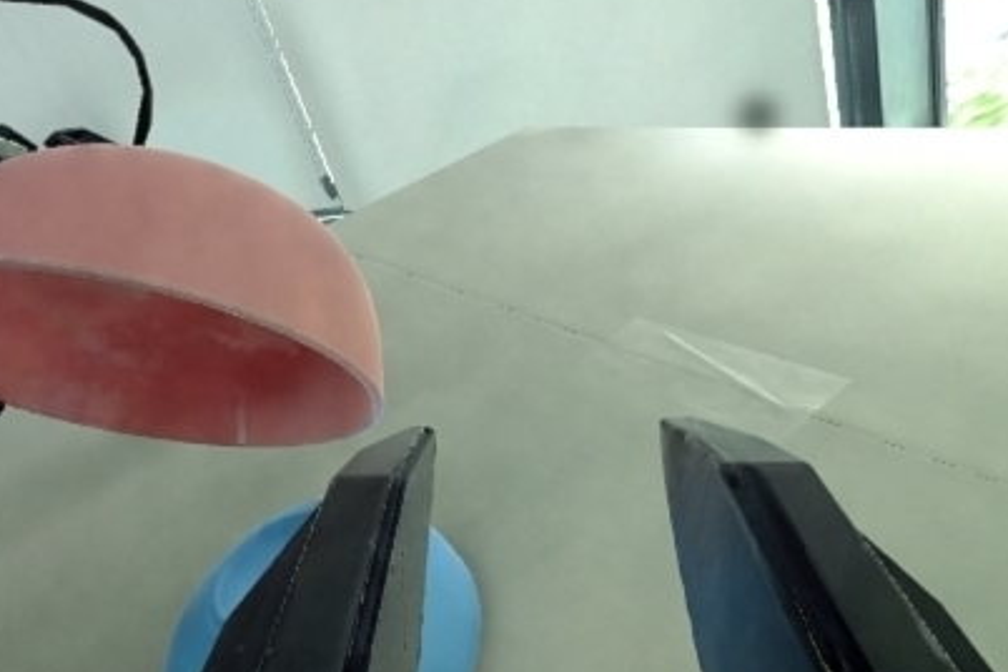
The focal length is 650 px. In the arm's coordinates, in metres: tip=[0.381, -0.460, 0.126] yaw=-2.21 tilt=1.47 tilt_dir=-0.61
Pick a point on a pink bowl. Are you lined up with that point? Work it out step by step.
Pink bowl: at (11, 257)
Going straight down, the gripper lands: below the picture
Gap right in the picture ≈ -0.091 m
Gap up in the picture ≈ 0.033 m
Picture right, in the arm's axes = (cos(yaw), sin(yaw)) = (cos(-2.21), sin(-2.21)) = (-0.597, -0.803)
Picture up, in the arm's axes = (-sin(yaw), cos(yaw)) = (0.803, -0.597)
Move = gap right * picture right + gap up * picture up = -0.091 * (-0.597, -0.803) + 0.033 * (0.803, -0.597) = (0.081, 0.053) m
Target = tip + move = (0.381, -0.460) + (0.081, 0.053) = (0.462, -0.407) m
Distance to move = sqrt(0.081^2 + 0.053^2) = 0.097 m
Lined up (within 0.02 m)? 0.097 >= 0.02, so no
